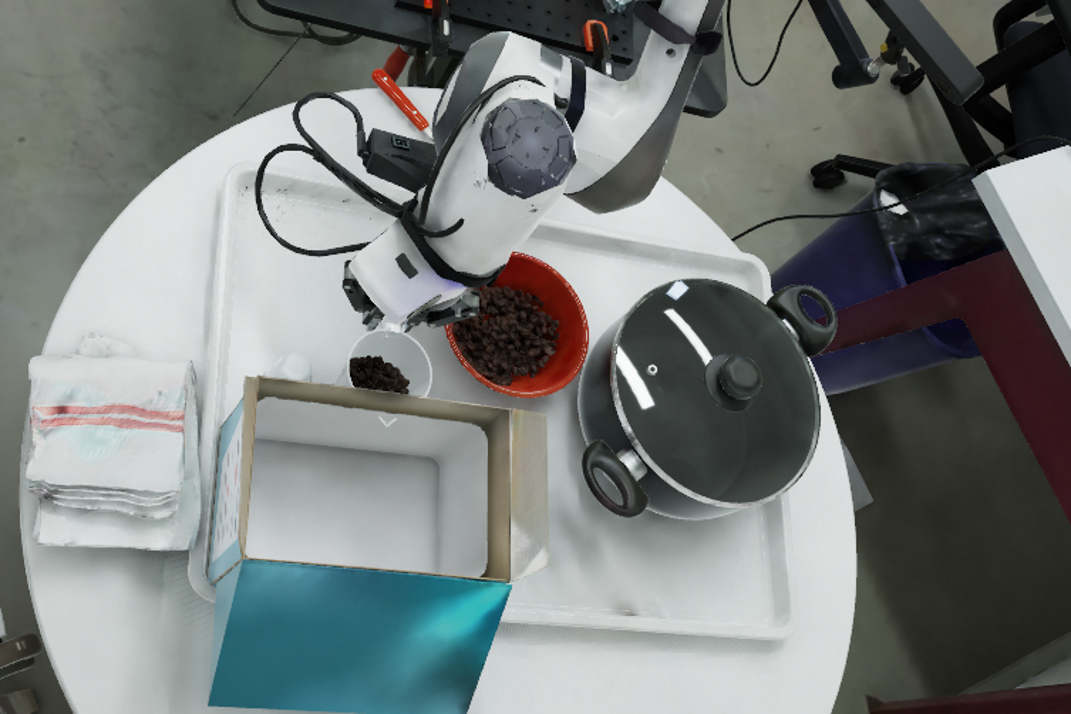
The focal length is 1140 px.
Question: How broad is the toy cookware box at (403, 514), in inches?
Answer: Around 11.5 in

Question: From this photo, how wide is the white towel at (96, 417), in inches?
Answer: Around 5.8 in

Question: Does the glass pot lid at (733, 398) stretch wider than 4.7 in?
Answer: Yes

